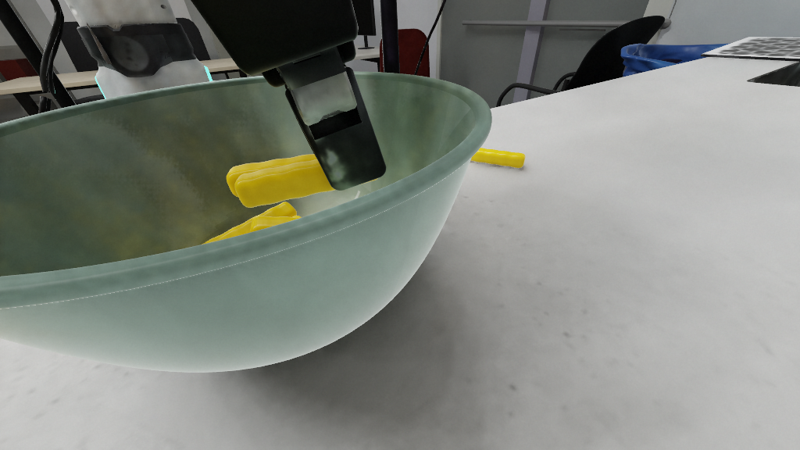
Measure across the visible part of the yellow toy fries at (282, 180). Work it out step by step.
Actual span ≈ 1.2 cm
Opposite edges: (280, 167), (287, 199)
Span in pixels = √((287 - 280)² + (199 - 167)²) = 33 px
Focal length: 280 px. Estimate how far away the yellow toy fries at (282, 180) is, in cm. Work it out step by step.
Depth = focal length × actual span / span in pixels = 280 × 1.2 / 33 = 10.2 cm
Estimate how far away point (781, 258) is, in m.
0.15
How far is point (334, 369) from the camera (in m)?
0.11
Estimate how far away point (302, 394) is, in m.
0.11
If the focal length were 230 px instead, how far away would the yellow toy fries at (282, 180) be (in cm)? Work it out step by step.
Depth = focal length × actual span / span in pixels = 230 × 1.2 / 33 = 8.4 cm
